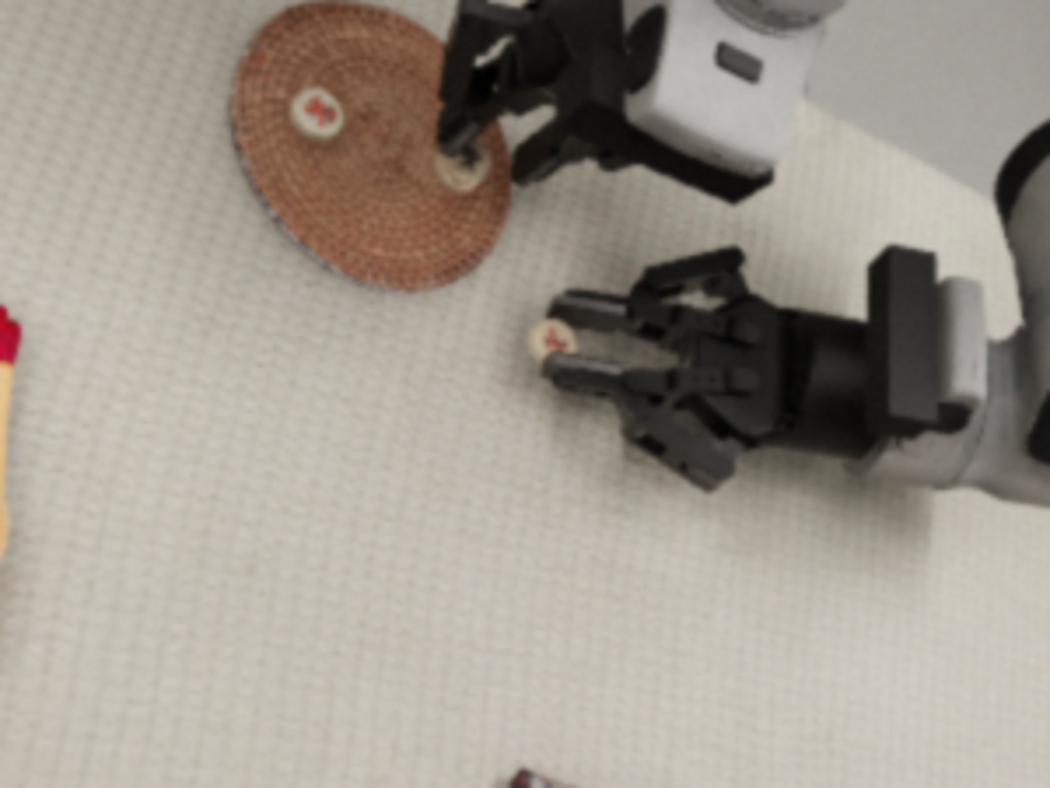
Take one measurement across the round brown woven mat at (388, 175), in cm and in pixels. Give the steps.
Actual span ≈ 15.8 cm
Edge pixels: (273, 16), (462, 276)
Apparent span = √((462 - 273)² + (276 - 16)²) = 321 px
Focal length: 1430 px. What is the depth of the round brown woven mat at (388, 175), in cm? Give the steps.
Distance = focal length × actual span / apparent span = 1430 × 15.8 / 321 = 70.4 cm
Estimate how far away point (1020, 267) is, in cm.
72.6
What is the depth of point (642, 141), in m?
0.557
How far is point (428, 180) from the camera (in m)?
0.735
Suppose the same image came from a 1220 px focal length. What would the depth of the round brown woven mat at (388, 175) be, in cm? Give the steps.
Distance = focal length × actual span / apparent span = 1220 × 15.8 / 321 = 60.0 cm
